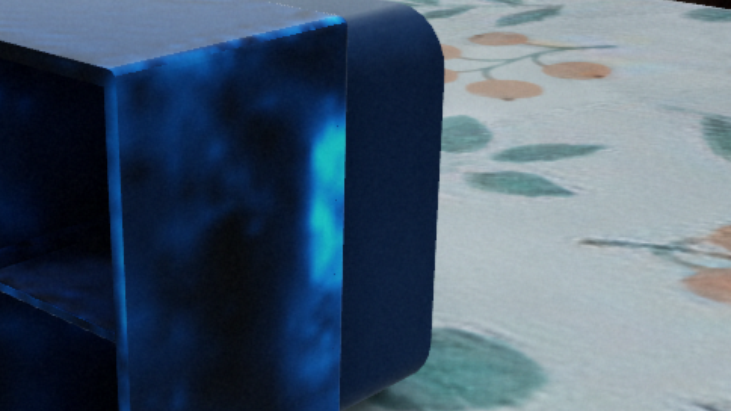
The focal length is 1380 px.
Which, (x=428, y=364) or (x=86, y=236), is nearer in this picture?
(x=86, y=236)

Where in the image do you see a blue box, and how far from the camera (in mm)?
(142, 259), 147 mm

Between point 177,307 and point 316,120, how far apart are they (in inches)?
1.11

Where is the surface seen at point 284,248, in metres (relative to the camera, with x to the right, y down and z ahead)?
(-0.010, 0.005, 0.164)

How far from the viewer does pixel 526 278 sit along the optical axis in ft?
0.826

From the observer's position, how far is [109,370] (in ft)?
0.623

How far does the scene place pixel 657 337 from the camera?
228 millimetres

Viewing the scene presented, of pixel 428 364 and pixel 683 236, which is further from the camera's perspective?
pixel 683 236

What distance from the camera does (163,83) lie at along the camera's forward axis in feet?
0.470

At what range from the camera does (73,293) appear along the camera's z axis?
0.162 metres

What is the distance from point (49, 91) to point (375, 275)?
0.162 ft

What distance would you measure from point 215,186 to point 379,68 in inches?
1.35

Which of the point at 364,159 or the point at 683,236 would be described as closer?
the point at 364,159

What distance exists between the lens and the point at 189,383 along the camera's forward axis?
0.157m

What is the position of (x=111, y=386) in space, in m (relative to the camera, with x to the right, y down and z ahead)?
(-0.036, 0.025, 0.191)

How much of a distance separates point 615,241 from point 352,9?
4.12 inches

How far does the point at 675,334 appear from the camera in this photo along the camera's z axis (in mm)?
229

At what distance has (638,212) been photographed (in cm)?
28.7
